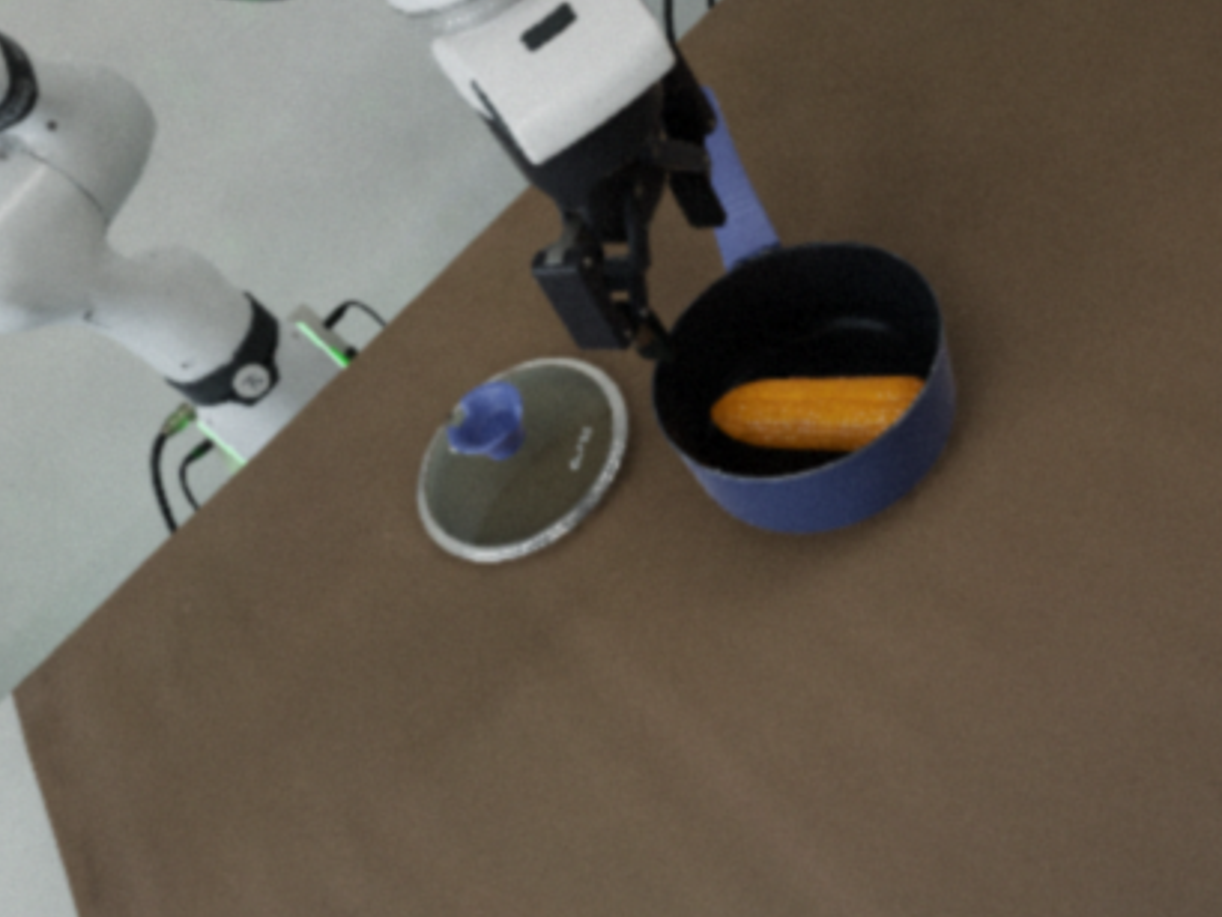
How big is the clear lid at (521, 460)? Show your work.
True size ≈ 17.2 cm
Endpoints: (439, 543), (606, 376)
Size in the image = √((606 − 439)² + (543 − 376)²) = 236 px
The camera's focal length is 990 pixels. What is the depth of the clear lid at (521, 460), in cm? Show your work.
Depth = focal length × true size ÷ size in the image = 990 × 17.2 ÷ 236 = 72.2 cm
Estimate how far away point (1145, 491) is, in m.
0.525
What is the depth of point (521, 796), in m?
0.601
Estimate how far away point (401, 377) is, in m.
0.856
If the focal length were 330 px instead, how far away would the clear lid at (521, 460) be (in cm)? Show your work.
Depth = focal length × true size ÷ size in the image = 330 × 17.2 ÷ 236 = 24.1 cm
